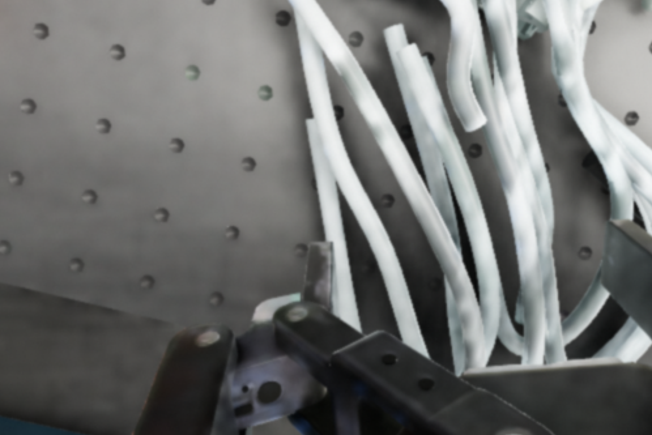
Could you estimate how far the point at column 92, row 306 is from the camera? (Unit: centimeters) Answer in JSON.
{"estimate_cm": 22}
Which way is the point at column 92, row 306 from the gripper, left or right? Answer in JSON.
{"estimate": "left"}
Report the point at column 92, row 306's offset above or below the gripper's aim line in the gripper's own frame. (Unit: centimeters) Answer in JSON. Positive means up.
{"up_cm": -4}
